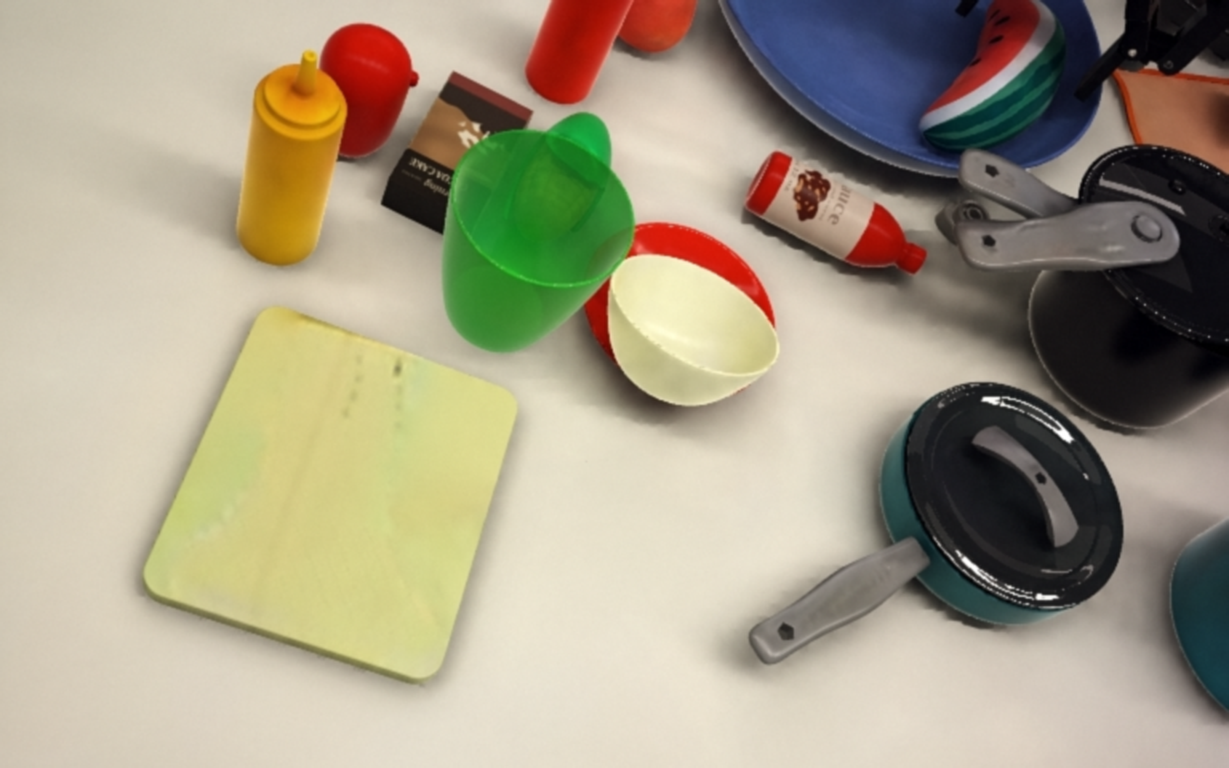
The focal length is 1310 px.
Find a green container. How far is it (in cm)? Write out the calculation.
Position in the image: (540, 266)
Endpoints: (445, 307), (596, 156)
Span in the image = sqrt((596 - 445)^2 + (307 - 156)^2) = 214 px
Real span: about 9.1 cm
Distance from the camera = focal length * real span / span in the image = 1310 * 9.1 / 214 = 55.7 cm
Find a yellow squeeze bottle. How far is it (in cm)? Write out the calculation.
Position in the image: (277, 156)
Endpoints: (246, 151), (335, 163)
Span in the image = sqrt((335 - 246)^2 + (163 - 151)^2) = 90 px
Real span: about 3.4 cm
Distance from the camera = focal length * real span / span in the image = 1310 * 3.4 / 90 = 49.5 cm
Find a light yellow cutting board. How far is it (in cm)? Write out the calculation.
Position in the image: (276, 506)
Endpoints: (196, 446), (478, 540)
Span in the image = sqrt((478 - 196)^2 + (540 - 446)^2) = 297 px
Real span: about 11.5 cm
Distance from the camera = focal length * real span / span in the image = 1310 * 11.5 / 297 = 50.7 cm
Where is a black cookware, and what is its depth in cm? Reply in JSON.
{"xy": [1180, 237], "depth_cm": 62.6}
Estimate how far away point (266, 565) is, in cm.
49.1
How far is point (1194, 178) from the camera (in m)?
0.656
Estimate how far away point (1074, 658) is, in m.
0.604
